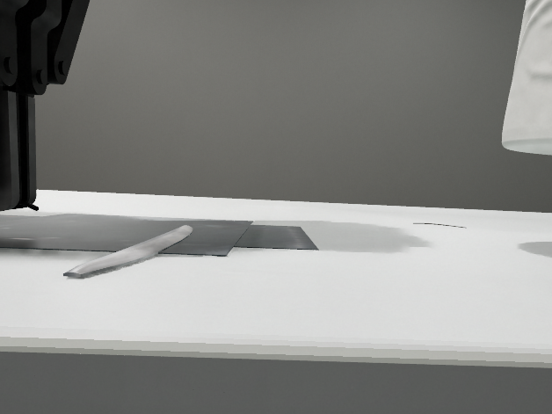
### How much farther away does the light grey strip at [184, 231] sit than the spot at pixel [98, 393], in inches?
Looks like 5.5 in.

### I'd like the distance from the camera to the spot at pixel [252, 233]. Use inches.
The camera is 9.5 in from the spot at pixel [252, 233].

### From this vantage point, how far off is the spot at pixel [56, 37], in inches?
About 8.2 in.

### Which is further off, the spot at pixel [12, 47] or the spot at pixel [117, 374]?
Probably the spot at pixel [12, 47].

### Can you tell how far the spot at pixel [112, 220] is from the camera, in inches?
Looks like 11.0 in.

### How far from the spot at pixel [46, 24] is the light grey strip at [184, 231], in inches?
~3.4 in

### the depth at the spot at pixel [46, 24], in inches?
The camera is 7.6 in from the spot at pixel [46, 24].

